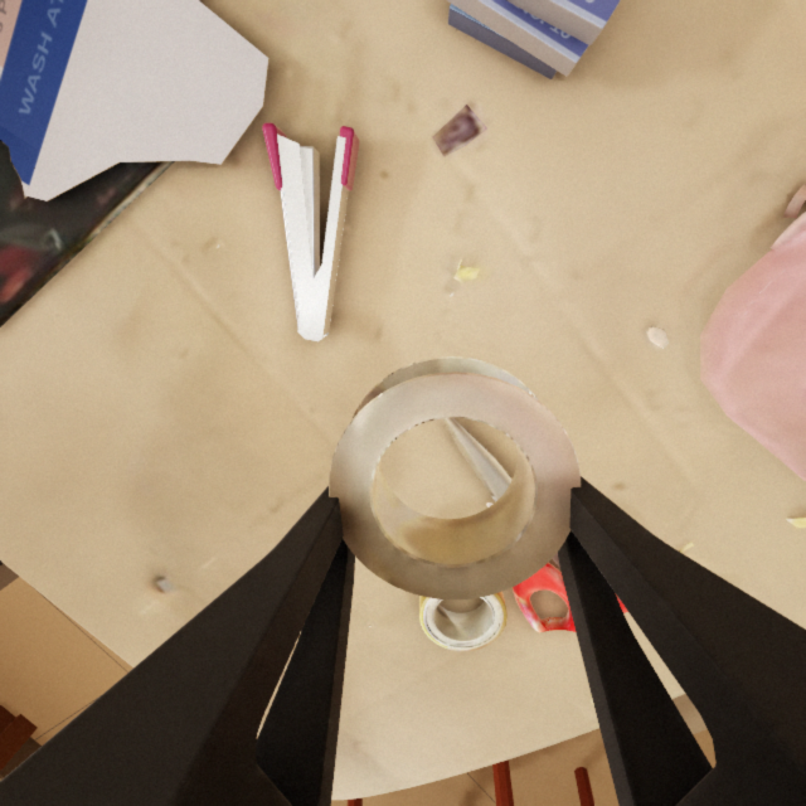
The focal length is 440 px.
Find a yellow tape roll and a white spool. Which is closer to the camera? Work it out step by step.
Yellow tape roll: at (486, 622), depth ≈ 26.5 cm
White spool: at (477, 563), depth ≈ 9.8 cm
Depths: 9.8 < 26.5
Answer: white spool
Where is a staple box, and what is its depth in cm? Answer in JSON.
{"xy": [538, 38], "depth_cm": 17.5}
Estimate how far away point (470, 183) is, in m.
0.215
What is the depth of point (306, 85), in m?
0.207
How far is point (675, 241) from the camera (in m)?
0.217
